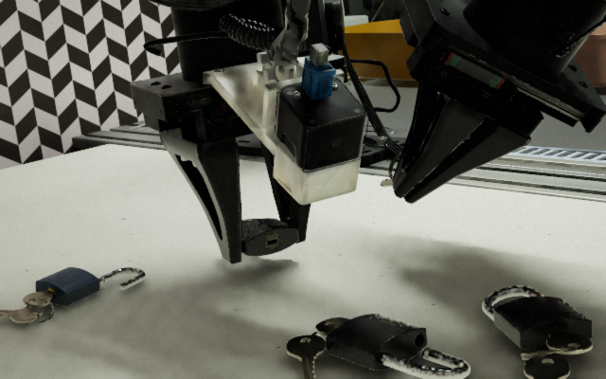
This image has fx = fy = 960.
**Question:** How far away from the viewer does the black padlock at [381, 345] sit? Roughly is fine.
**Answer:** 0.39m

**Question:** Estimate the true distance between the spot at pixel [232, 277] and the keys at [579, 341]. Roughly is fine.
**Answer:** 0.21m

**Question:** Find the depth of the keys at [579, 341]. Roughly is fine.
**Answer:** 0.38m

